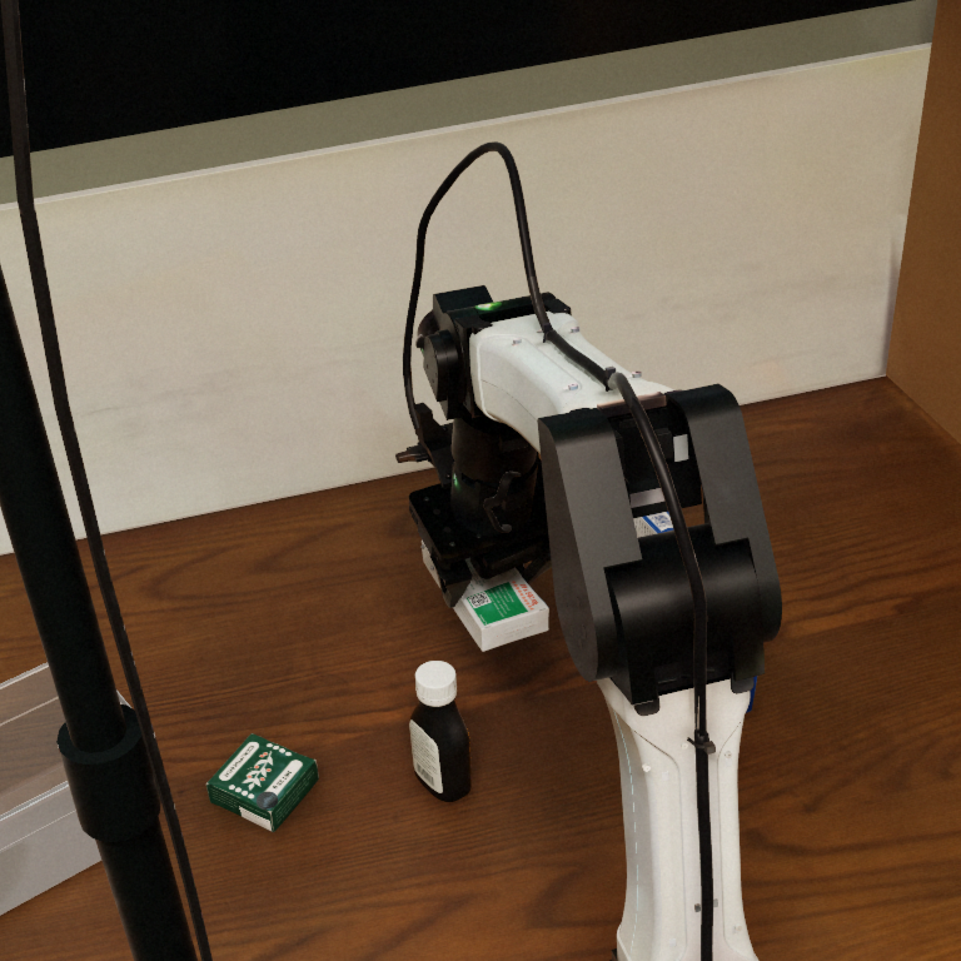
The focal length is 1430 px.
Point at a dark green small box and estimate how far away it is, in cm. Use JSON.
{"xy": [278, 775], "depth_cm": 111.2}
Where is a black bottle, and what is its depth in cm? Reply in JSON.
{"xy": [443, 747], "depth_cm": 107.0}
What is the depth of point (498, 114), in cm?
134.1
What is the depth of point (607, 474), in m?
0.657
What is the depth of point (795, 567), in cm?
129.4
